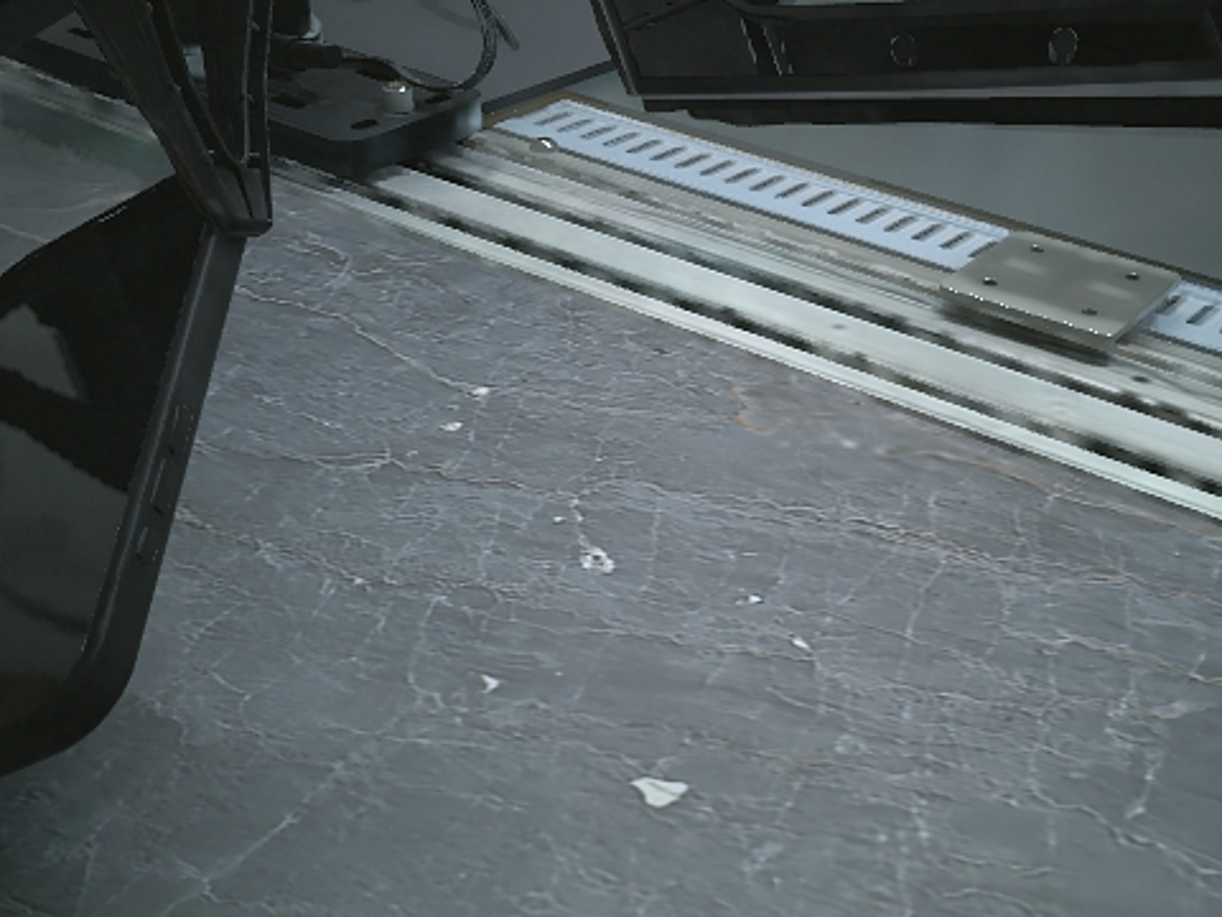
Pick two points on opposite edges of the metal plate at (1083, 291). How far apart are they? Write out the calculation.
Physical span ~ 5.9 cm
Edges: (970, 261), (1148, 310)
Apparent span = sqrt((1148 - 970)**2 + (310 - 261)**2) = 185 px
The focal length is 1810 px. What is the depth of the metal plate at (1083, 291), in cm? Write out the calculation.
Depth = focal length * physical span / apparent span = 1810 * 5.9 / 185 = 57.7 cm
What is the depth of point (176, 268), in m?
0.36
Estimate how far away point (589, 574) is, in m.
0.42
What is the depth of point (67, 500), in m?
0.33
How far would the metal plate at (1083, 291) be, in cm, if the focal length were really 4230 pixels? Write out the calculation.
Depth = focal length * physical span / apparent span = 4230 * 5.9 / 185 = 134.9 cm
